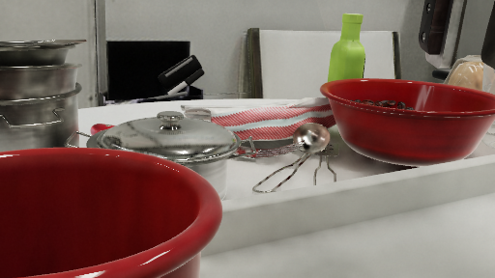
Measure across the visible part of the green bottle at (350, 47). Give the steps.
Actual size ≈ 3.4 cm
Edge pixels: (332, 47), (364, 47)
Apparent size = 364 − 332 = 32 px
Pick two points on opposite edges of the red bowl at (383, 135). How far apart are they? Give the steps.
Actual size ≈ 12.5 cm
Edge pixels: (334, 117), (489, 129)
Apparent size = √((489 − 334)² + (129 − 117)²) = 155 px
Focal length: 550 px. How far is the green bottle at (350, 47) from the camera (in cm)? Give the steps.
Distance from the camera = focal length × actual size / apparent size = 550 × 3.4 / 32 = 58.4 cm
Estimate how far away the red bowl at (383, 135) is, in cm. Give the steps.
Distance from the camera = focal length × actual size / apparent size = 550 × 12.5 / 155 = 44.4 cm
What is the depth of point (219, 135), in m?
0.352
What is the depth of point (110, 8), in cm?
124.9
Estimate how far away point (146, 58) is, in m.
1.303
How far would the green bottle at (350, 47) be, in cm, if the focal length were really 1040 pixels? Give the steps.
Distance from the camera = focal length × actual size / apparent size = 1040 × 3.4 / 32 = 110.5 cm
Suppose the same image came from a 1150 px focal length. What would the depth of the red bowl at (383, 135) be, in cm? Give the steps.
Distance from the camera = focal length × actual size / apparent size = 1150 × 12.5 / 155 = 92.7 cm
